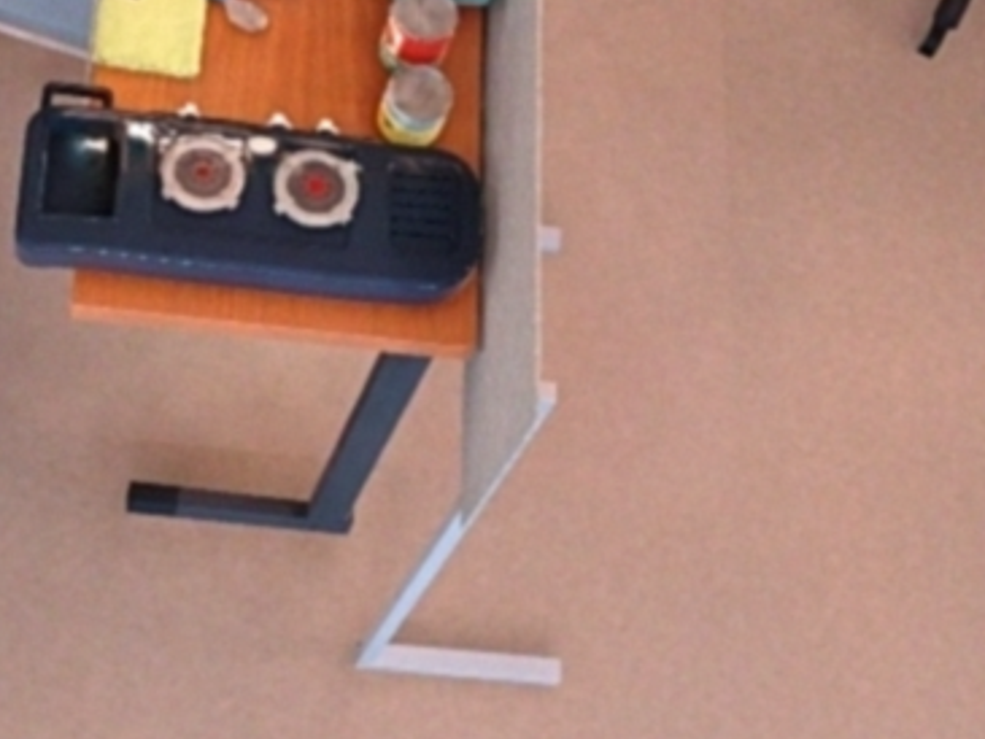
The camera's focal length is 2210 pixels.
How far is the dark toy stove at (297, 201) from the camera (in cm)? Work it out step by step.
True size ≈ 44.8 cm
Opposite edges: (22, 171), (480, 221)
Apparent size = √((480 - 22)² + (221 - 171)²) = 461 px
Distance = focal length × true size / apparent size = 2210 × 44.8 / 461 = 214.8 cm
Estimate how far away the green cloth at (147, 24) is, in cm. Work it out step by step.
True size ≈ 10.7 cm
Opposite edges: (97, 17), (202, 33)
Apparent size = √((202 - 97)² + (33 - 17)²) = 106 px
Distance = focal length × true size / apparent size = 2210 × 10.7 / 106 = 223.1 cm
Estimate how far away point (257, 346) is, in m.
2.911
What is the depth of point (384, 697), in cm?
274.9
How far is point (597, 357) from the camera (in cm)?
298.5
